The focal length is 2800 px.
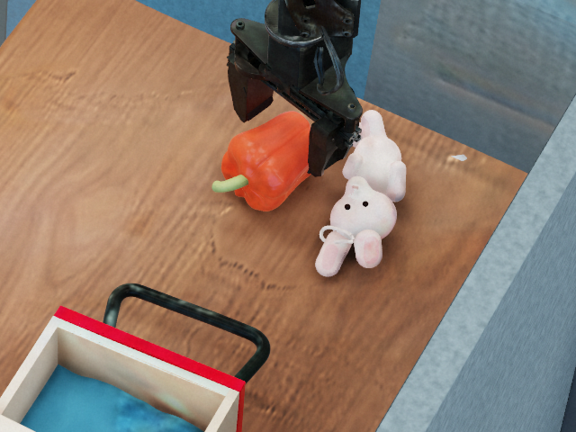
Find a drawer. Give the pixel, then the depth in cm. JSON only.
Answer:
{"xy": [66, 347], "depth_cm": 155.9}

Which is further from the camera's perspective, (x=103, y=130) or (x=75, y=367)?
(x=103, y=130)

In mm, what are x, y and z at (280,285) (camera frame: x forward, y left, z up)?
(1680, 5, -42)

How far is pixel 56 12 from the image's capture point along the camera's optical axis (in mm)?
1804

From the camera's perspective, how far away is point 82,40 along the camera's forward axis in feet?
5.874

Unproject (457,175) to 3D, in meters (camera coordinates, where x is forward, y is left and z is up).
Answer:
(1.739, -0.106, 0.025)

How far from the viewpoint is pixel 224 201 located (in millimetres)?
1717

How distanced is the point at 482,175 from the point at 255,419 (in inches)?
9.22

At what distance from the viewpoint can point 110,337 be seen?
1545mm

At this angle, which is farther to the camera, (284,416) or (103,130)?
(103,130)

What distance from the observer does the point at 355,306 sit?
167.3 centimetres

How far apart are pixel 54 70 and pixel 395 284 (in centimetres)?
26.7

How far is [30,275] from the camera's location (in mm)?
1674

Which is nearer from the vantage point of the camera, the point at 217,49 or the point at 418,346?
the point at 418,346

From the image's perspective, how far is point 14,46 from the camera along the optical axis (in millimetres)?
1784

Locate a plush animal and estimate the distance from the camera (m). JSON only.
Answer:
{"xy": [357, 225], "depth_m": 1.682}

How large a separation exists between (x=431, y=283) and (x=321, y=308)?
0.229ft

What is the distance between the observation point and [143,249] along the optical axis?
1.690 meters

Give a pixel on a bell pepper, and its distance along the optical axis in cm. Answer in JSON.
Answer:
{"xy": [265, 147], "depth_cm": 168.4}

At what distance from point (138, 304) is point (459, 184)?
0.721 feet
